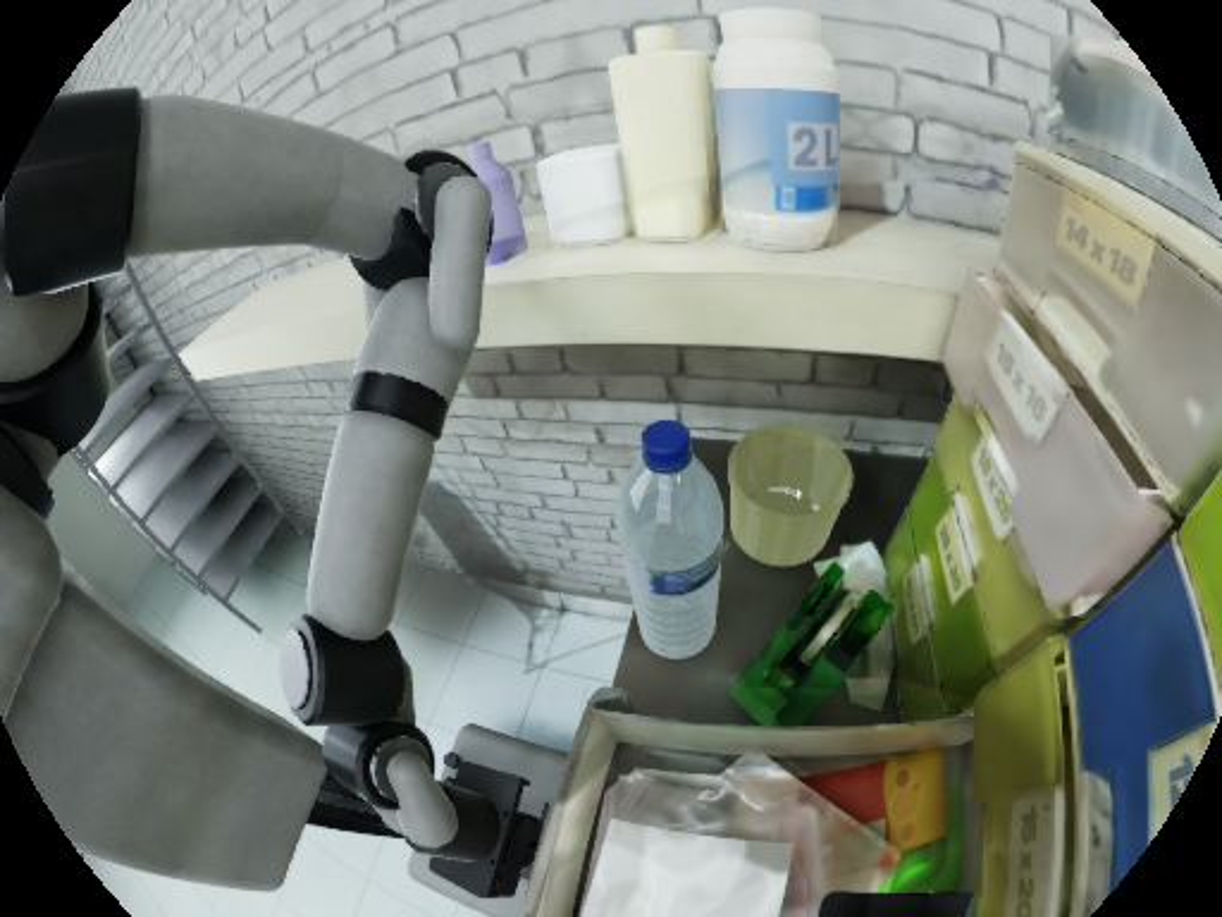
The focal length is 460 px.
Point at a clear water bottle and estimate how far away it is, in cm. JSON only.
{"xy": [683, 524], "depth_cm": 31.5}
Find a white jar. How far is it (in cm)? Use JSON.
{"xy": [793, 118], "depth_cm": 27.8}
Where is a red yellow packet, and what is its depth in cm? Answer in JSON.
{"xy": [877, 791], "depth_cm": 24.8}
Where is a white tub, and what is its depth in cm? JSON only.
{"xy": [578, 216], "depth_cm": 41.9}
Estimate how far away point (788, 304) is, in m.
0.346
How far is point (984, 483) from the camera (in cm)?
27.2
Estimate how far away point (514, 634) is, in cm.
135.2
